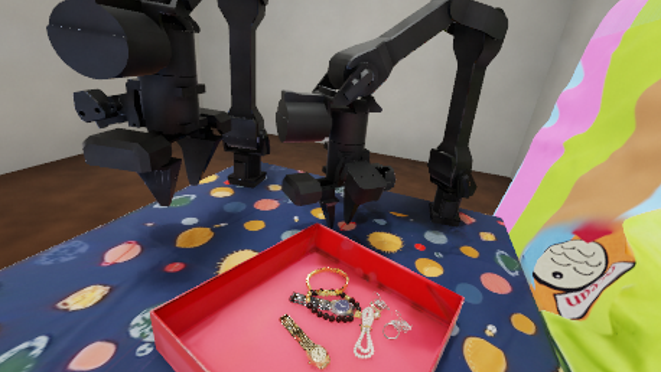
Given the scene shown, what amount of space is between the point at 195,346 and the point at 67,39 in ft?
0.965

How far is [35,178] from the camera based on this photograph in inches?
69.20

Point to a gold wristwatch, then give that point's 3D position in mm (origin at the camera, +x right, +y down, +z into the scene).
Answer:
(316, 355), at (-9, 175, 306)

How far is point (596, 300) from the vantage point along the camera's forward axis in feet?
1.212

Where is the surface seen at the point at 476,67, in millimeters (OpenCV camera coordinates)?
(258, -205, 461)

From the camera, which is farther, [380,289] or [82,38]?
[380,289]

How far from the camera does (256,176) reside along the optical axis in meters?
0.686

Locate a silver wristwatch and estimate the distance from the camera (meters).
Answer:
(345, 310), 0.360 meters

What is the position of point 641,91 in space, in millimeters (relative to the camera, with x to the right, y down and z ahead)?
(580, -175, 452)

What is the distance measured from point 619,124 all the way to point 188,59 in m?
0.742

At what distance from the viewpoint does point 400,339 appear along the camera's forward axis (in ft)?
1.098

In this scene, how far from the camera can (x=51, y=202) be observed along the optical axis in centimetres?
154.7

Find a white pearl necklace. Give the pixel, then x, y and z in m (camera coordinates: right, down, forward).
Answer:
(367, 330), at (0.049, 0.170, 0.337)

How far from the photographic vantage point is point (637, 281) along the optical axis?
32.8 centimetres

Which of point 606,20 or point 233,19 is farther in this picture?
point 606,20

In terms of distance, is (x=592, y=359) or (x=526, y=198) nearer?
(x=592, y=359)

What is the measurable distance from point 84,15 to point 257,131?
1.220 feet

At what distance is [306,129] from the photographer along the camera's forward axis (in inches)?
15.04

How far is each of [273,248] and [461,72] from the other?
0.431 m

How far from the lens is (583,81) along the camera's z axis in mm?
628
